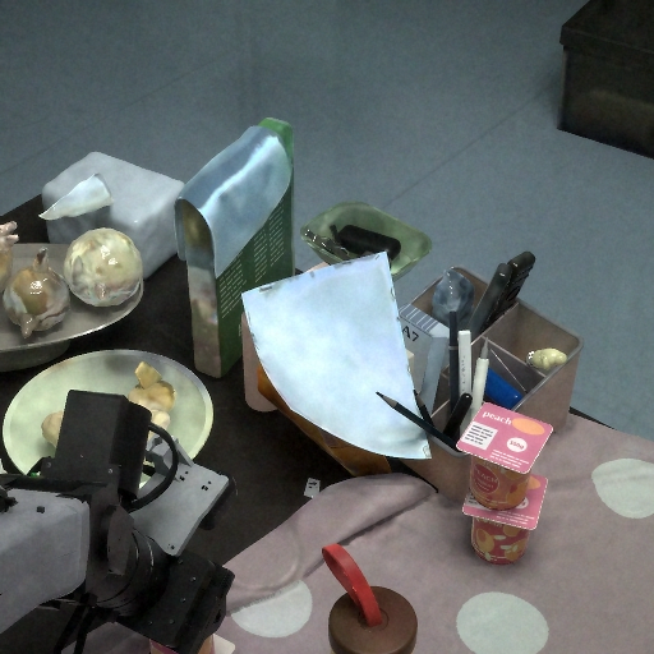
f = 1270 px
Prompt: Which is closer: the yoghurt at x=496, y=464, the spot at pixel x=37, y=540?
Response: The spot at pixel x=37, y=540.

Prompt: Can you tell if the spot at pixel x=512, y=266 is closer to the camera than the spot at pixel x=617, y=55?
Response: Yep.

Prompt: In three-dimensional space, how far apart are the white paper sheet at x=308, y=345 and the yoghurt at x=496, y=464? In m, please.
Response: 0.226 meters.

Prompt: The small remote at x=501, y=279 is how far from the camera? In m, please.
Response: 1.138 meters.

